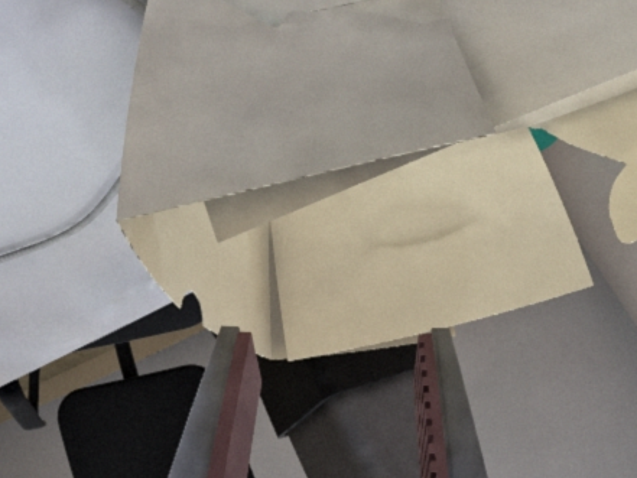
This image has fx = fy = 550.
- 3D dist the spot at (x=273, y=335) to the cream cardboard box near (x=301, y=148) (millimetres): 134
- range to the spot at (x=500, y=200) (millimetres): 223
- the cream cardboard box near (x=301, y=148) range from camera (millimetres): 100
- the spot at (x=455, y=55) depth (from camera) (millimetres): 103
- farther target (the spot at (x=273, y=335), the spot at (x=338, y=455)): spot at (x=338, y=455)
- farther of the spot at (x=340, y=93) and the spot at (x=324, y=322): spot at (x=324, y=322)
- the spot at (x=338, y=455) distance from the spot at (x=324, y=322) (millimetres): 321
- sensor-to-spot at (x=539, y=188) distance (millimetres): 221
